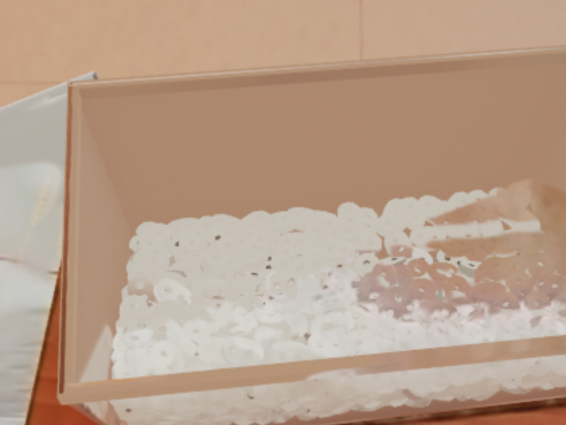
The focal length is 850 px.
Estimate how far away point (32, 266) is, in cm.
82.9
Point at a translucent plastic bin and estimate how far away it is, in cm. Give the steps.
Position in the image: (264, 128)
Opposite edges: (358, 60), (385, 418)
Span in the image = sqrt((385 - 358)^2 + (418 - 60)^2) = 359 px
Physical span: about 19.7 cm
Distance from the camera = focal length * physical span / span in the image = 850 * 19.7 / 359 = 46.6 cm
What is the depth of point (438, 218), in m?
0.54
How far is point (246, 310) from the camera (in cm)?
47.1
